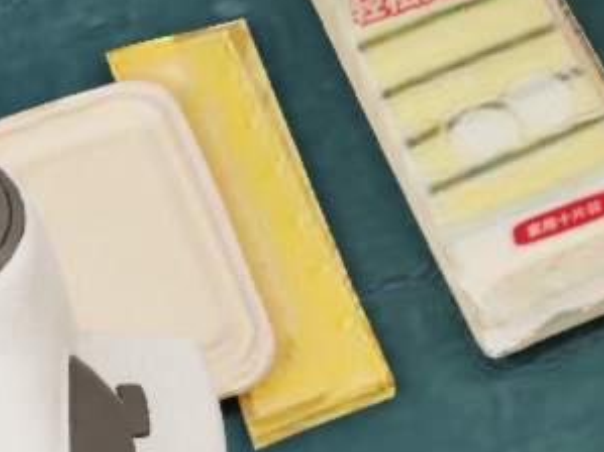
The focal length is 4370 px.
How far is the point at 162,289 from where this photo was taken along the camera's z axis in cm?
208.4

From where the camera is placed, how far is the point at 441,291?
2.106 m

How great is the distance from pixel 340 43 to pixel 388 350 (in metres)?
0.159

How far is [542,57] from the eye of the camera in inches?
82.19

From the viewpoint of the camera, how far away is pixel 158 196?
2113 millimetres

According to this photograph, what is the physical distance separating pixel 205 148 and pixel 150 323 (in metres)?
0.112

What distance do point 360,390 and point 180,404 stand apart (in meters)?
0.565

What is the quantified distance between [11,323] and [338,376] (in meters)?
0.717

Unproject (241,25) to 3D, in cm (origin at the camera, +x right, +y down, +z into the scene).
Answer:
(-3.0, -10.0, 218.1)

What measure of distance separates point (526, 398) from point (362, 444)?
0.081 meters

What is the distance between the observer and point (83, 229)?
210.6cm

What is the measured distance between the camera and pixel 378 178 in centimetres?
214.4

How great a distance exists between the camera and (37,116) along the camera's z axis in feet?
7.014

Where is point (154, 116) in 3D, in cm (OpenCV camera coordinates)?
(-7.2, -5.4, 213.5)

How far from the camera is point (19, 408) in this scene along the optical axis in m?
1.356

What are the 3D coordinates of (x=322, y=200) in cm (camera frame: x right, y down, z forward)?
(1.0, -1.2, 213.9)

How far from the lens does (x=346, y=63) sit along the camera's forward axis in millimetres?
2145

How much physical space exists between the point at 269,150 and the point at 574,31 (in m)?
0.163
